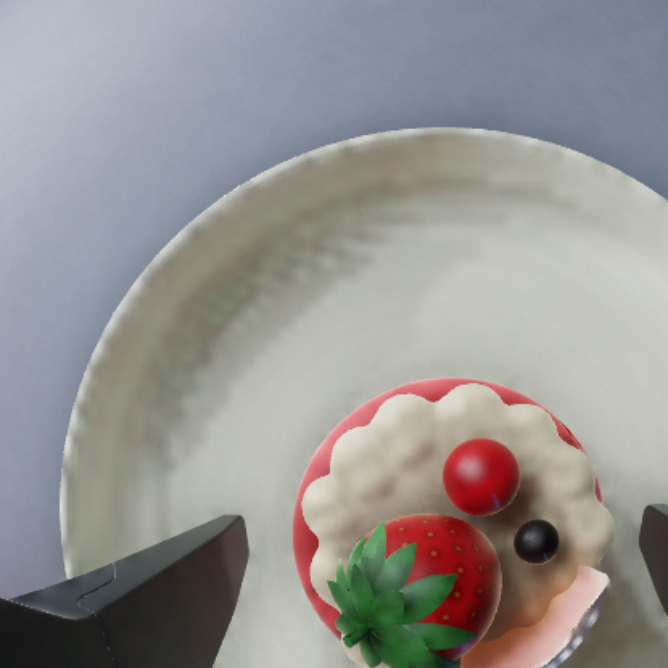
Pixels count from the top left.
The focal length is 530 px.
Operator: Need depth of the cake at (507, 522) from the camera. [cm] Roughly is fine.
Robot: Close to 8 cm.
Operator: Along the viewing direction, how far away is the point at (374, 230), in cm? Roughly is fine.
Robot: I'd say 14 cm.
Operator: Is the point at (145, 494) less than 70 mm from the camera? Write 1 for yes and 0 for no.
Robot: 0
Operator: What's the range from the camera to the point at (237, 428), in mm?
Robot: 141 mm, roughly.
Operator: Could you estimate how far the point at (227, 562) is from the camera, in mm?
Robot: Looks like 94 mm.
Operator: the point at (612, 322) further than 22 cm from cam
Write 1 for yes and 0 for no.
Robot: 0
